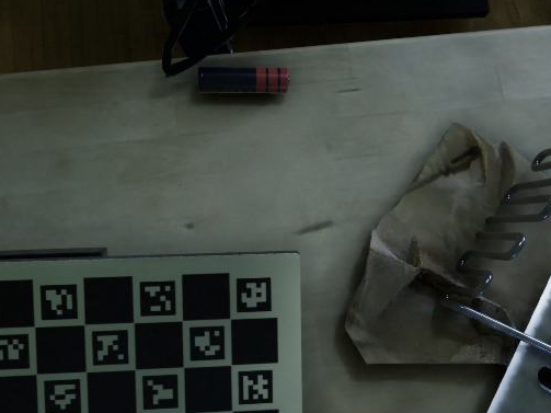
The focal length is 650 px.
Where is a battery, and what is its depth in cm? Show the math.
Position in the image: (230, 83)
Endpoints: (198, 79), (288, 79)
Size in pixels = 288 - 198 = 90 px
Real size ~ 4.9 cm
Distance from the camera = focal length * real size / size in pixels = 650 * 4.9 / 90 = 35.4 cm
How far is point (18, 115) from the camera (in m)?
0.352
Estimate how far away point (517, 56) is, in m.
0.387
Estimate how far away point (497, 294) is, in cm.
34.2
